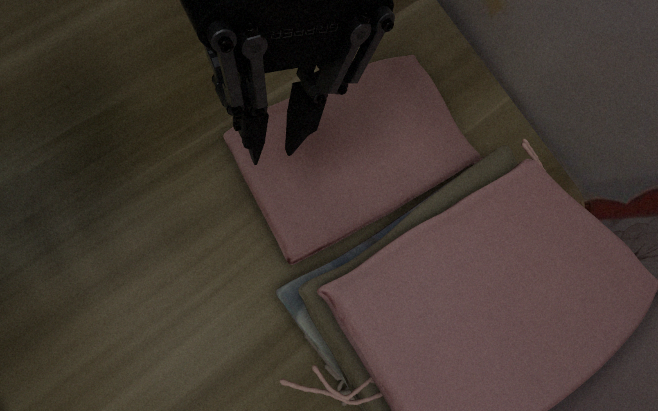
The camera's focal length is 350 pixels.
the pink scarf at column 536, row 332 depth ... 269 mm
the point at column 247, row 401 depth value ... 344 mm
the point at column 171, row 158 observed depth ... 366 mm
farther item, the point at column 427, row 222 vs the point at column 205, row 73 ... the point at column 205, row 73
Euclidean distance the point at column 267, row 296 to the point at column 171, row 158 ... 177 mm
